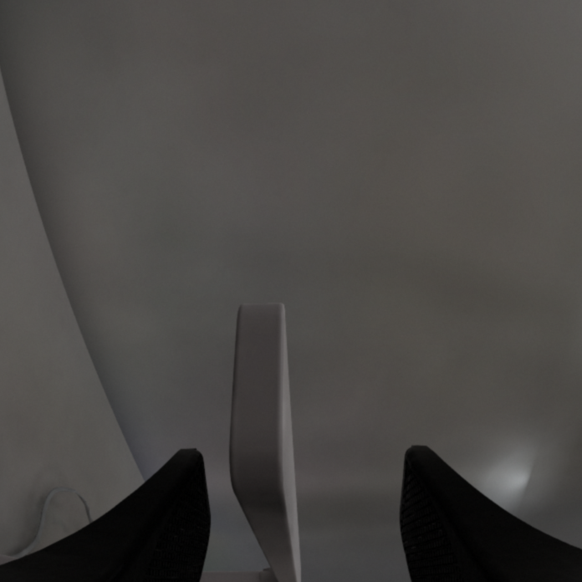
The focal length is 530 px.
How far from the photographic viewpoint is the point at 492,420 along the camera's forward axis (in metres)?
0.858

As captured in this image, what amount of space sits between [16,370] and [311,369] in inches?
16.90

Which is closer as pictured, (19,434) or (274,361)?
(274,361)

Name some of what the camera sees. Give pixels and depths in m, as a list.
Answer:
- white desk lamp [260, 426]: 0.079 m

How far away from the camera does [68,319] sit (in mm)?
710

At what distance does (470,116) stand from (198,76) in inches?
12.99

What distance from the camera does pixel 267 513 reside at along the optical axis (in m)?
0.090

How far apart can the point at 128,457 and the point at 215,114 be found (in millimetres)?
598

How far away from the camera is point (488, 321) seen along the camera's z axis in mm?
754

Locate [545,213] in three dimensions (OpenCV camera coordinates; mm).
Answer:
(348, -110, 665)

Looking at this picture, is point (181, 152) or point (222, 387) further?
point (222, 387)

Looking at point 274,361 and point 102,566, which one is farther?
point 274,361

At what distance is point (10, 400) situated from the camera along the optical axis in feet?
1.759

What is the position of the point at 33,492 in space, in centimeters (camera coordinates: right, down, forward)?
(-31.0, 23.6, 54.8)

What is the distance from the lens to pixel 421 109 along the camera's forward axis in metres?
0.602

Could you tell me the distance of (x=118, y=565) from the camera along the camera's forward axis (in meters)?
0.063

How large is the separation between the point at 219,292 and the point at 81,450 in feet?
0.999

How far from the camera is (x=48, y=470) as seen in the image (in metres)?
0.595
